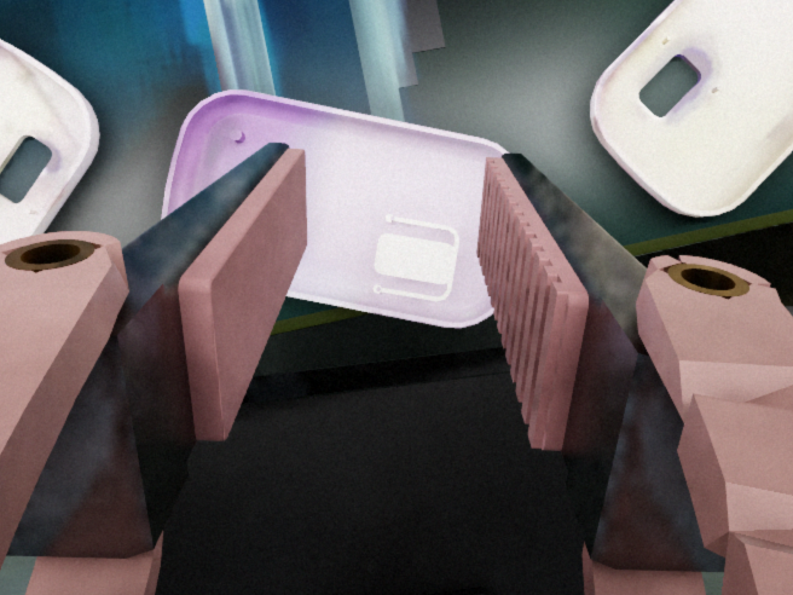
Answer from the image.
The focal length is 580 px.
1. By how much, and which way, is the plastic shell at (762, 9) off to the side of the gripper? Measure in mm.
96 millimetres to the right
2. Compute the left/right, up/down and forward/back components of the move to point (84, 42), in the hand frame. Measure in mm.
81 millimetres to the left, 26 millimetres up, 56 millimetres forward
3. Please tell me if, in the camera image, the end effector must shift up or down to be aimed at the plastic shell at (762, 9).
Up
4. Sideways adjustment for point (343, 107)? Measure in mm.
14 millimetres to the left
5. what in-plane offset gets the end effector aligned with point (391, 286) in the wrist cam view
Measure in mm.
2 millimetres to the left, 31 millimetres down
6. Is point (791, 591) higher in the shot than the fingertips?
No
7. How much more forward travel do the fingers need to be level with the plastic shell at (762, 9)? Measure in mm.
60 millimetres
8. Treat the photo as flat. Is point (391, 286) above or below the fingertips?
Below
